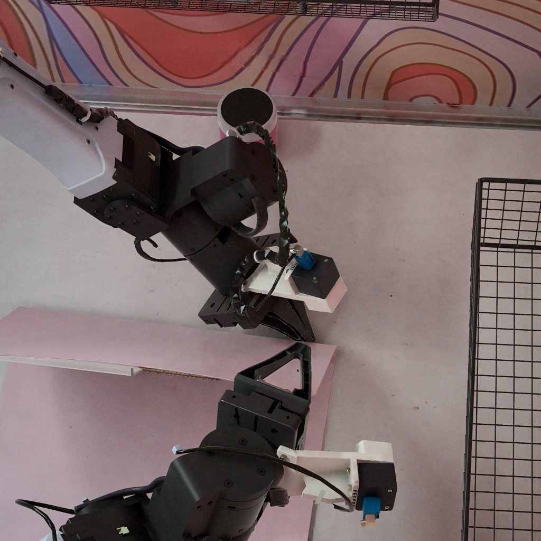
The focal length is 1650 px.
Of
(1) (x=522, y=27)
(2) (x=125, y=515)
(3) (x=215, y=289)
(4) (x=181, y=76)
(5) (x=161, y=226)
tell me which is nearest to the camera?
(2) (x=125, y=515)

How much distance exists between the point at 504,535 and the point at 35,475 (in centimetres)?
42.8

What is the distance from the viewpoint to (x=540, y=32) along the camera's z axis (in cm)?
166.8

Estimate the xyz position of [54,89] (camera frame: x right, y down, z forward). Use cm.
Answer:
(-17.6, -14.8, 134.3)

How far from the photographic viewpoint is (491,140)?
169.8 centimetres

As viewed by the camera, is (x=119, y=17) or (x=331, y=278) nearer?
(x=331, y=278)

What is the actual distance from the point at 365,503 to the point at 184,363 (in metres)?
0.22

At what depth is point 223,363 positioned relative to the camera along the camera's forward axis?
140.9 cm

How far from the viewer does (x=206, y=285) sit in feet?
5.30

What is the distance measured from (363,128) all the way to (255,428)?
0.54m

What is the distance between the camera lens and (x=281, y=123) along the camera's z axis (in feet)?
5.63

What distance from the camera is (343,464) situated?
1262 millimetres

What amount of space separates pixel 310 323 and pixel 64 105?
0.36 m

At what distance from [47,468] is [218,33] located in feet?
1.64

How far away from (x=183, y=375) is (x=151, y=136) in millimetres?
236

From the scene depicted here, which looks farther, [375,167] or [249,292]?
[375,167]

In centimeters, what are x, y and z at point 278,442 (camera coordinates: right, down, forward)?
(0.6, 13.1, 125.4)

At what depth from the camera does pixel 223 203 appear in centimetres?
144.2

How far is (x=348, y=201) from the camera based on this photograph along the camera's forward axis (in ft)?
5.46

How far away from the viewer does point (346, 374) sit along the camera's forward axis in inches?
61.32

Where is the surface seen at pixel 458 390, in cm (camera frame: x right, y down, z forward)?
(17.6, 11.2, 154.5)

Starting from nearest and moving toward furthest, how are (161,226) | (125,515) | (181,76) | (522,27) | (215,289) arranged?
1. (125,515)
2. (161,226)
3. (215,289)
4. (522,27)
5. (181,76)

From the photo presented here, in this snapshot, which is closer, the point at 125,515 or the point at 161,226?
the point at 125,515
